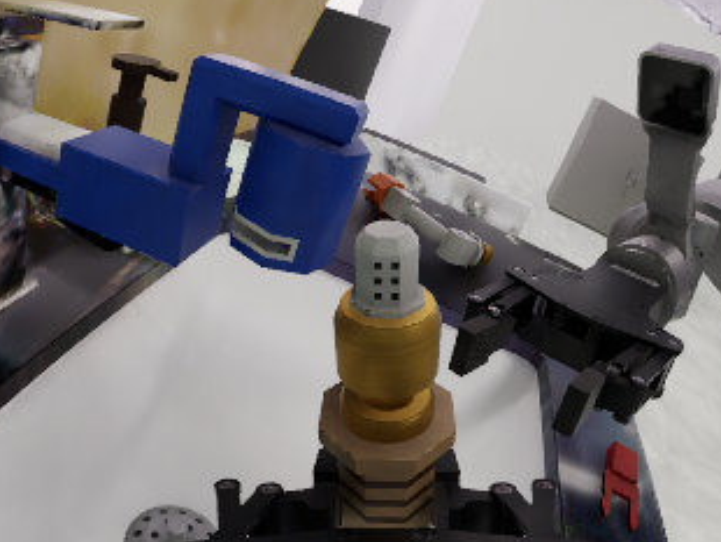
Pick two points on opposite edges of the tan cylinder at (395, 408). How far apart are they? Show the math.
Real size ~ 3.4 cm
Edge pixels: (321, 408), (452, 408)
Size in pixels = 452 - 321 = 131 px
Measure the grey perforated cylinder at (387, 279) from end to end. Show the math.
Real size ~ 2.0 cm
Edge pixels: (387, 221), (387, 318)
Size in pixels = 318 - 221 = 97 px
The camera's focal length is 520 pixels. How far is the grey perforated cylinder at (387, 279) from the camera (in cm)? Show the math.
Depth = focal length * real size / size in pixels = 520 * 2.0 / 97 = 10.7 cm
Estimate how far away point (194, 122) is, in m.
0.185
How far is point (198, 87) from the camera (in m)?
0.178
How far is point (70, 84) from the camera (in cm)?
31.5
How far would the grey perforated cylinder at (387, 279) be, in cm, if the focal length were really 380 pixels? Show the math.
Depth = focal length * real size / size in pixels = 380 * 2.0 / 97 = 7.8 cm
